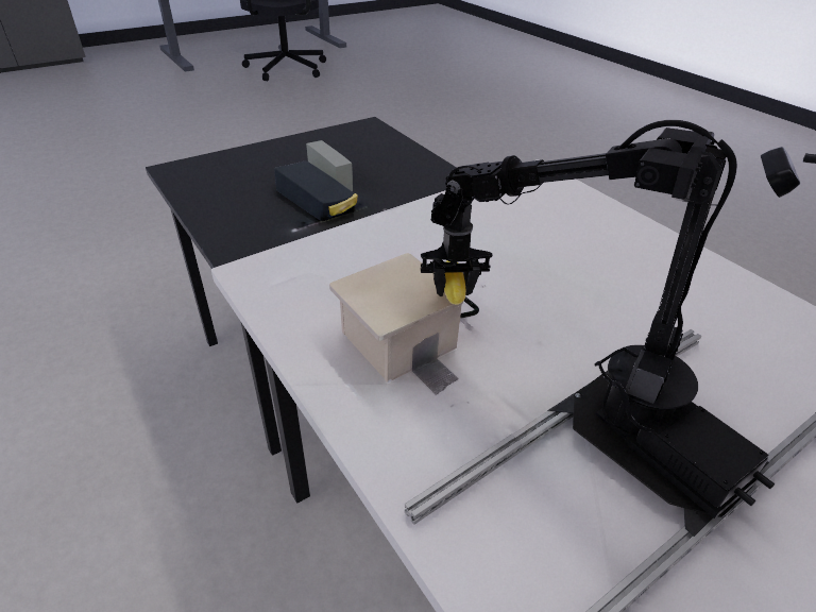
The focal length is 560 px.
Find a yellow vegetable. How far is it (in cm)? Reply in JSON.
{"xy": [454, 296], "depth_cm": 79.3}
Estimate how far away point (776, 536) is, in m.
0.68
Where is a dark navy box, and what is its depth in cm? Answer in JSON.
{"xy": [295, 181], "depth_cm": 137.5}
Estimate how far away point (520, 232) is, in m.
1.20
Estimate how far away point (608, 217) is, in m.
1.26
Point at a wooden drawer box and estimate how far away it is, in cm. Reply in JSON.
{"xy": [393, 309], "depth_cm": 83.0}
